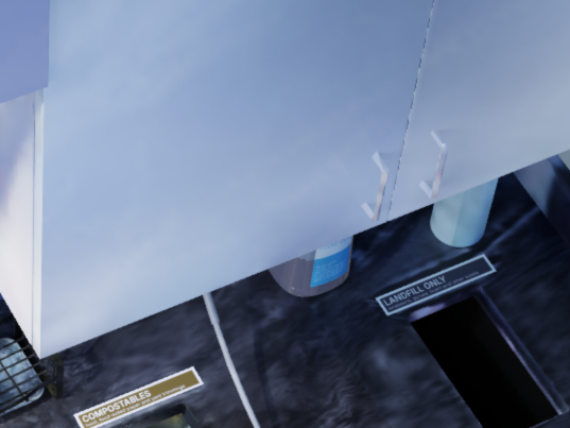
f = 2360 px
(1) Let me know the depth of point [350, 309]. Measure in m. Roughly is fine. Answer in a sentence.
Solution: The distance from the camera to point [350, 309] comes out to 3.3 metres.
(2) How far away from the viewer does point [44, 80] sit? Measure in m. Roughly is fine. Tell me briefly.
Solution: Measured from the camera, point [44, 80] is 2.3 metres away.
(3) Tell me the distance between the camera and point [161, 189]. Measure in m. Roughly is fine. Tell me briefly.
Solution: From the lens, point [161, 189] is about 2.5 metres away.
